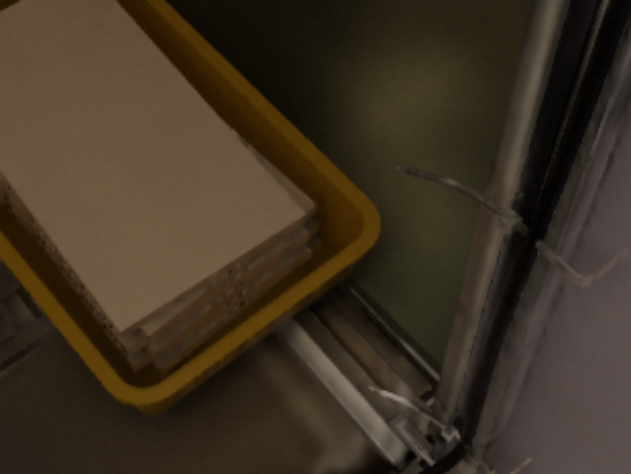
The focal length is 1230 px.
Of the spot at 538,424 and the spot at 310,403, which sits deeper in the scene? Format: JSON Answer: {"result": "spot at 310,403"}
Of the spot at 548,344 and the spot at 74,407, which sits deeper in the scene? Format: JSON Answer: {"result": "spot at 74,407"}
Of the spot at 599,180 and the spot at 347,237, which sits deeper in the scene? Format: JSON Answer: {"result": "spot at 347,237"}
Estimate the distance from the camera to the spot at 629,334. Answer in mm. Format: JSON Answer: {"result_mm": 378}
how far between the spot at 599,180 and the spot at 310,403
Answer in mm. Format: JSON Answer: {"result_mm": 238}
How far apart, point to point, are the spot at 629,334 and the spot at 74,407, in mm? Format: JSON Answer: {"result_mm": 265}
